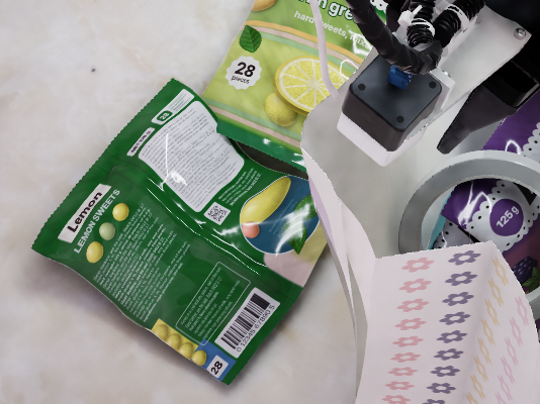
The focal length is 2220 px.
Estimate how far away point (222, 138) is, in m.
1.366
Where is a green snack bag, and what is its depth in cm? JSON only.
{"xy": [232, 240], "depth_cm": 132.6}
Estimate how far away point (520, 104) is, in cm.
103.1
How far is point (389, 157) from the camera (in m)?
0.990
